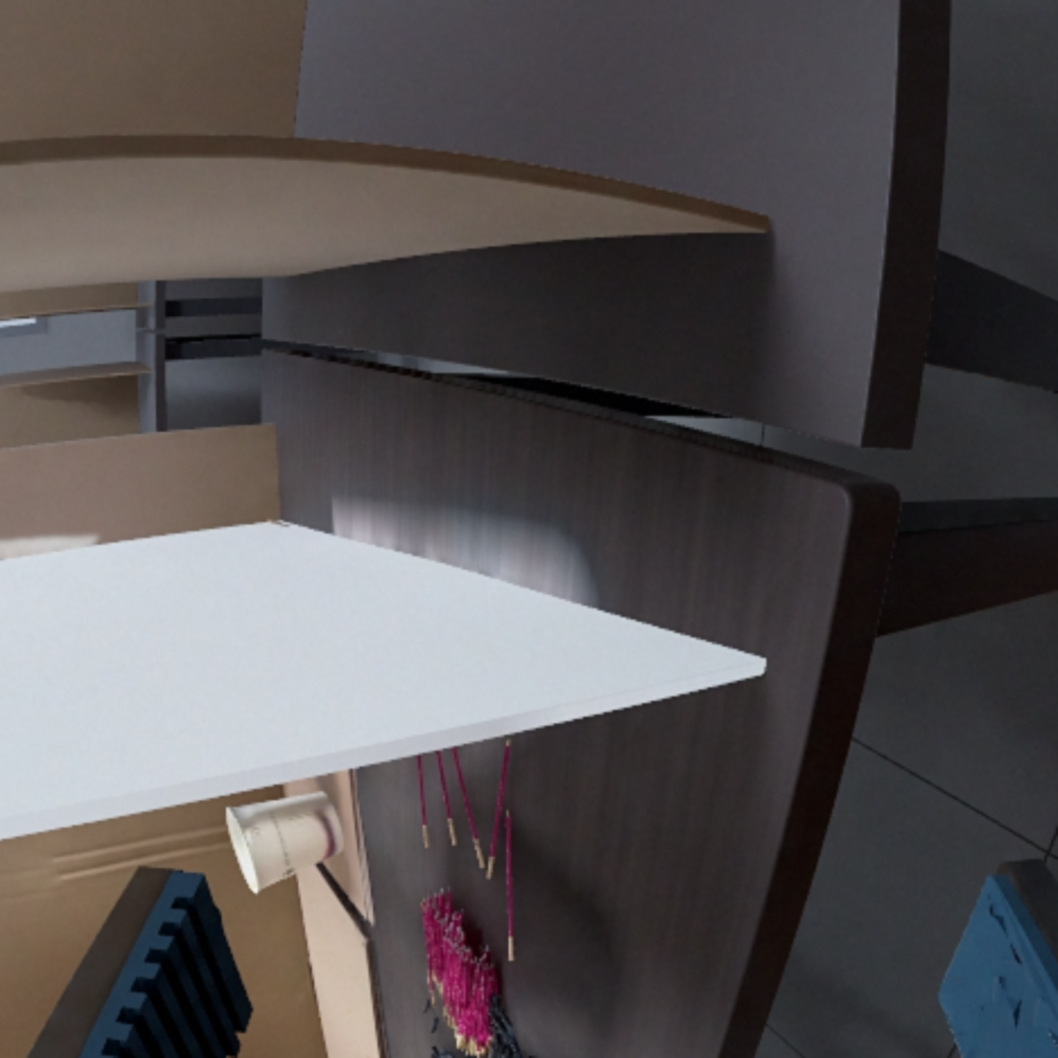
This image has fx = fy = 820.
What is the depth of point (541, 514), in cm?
32.7
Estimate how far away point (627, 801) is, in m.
0.31
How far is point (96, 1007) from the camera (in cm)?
6.5
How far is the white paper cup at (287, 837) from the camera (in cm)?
67.6
